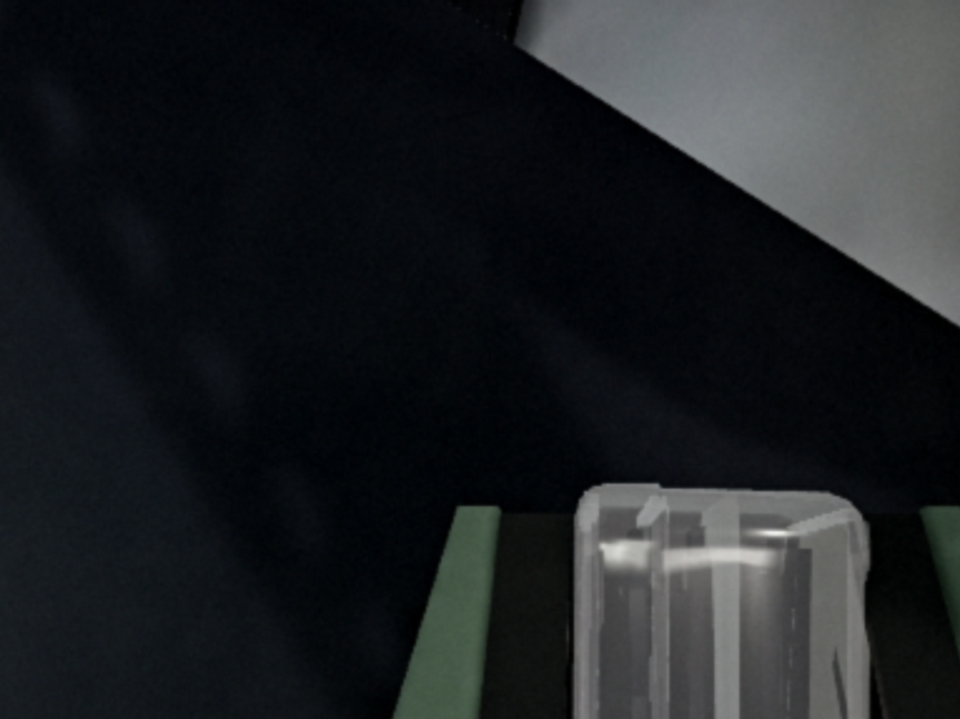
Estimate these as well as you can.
**How far sideways must you move the gripper to be aligned with the surface at (913, 419)? Roughly is fine.**
5cm right.

**How far in front of the end effector tip, along its axis, is the surface at (860, 467)? Roughly is fine.**
~13cm.

**Is the robot's tool lined up with the surface at (860, 467), allowing 3cm of error?**
Nope.

**Moving forward 7cm along where it's aimed, does the hand stay short of the surface at (913, 419)?**
Yep.

